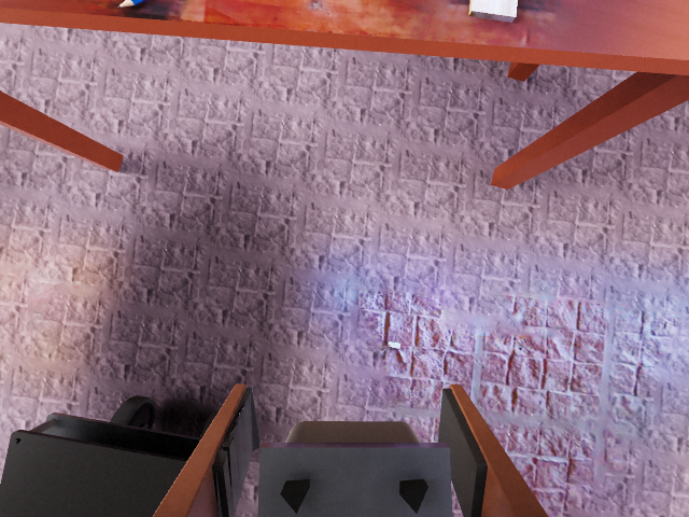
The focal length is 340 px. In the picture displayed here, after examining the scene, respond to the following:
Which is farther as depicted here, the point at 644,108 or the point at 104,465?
the point at 104,465

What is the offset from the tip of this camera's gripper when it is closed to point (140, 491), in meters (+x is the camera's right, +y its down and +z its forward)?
(-0.440, 0.440, 0.601)

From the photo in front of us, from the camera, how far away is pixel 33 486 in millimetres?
735

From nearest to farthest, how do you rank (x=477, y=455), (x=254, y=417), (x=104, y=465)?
(x=477, y=455) < (x=254, y=417) < (x=104, y=465)

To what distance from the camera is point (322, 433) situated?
0.059m

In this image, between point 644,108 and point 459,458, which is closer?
point 459,458

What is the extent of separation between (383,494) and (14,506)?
3.634 feet

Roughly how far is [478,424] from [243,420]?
79 millimetres

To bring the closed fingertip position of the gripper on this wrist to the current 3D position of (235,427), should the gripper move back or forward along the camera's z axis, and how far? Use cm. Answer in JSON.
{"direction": "back", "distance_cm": 2.3}

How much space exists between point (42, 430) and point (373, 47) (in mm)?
1043

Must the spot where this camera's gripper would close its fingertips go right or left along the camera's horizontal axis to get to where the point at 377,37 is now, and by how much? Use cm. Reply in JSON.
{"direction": "right", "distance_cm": 3.0}

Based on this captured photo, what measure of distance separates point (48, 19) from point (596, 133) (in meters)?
0.890

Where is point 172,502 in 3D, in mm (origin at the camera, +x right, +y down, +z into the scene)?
(-43, 61, 85)

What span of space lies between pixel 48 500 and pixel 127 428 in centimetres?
18.0

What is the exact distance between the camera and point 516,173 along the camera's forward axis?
3.318 ft

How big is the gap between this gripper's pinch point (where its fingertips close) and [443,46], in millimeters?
342

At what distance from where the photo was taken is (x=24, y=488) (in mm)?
735

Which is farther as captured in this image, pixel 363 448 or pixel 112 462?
pixel 112 462

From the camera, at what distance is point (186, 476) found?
92 millimetres

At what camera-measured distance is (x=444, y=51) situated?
0.335m

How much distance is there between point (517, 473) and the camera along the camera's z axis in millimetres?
93

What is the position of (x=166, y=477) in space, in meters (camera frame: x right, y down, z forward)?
(-0.384, 0.472, 0.736)

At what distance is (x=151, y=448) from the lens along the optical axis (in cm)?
82.7

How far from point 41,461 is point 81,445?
91 mm

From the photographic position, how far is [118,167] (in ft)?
3.770

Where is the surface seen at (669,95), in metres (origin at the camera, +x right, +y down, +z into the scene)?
(0.524, -0.263, 0.552)

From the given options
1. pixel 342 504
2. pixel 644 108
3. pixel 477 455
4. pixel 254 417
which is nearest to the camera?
pixel 342 504
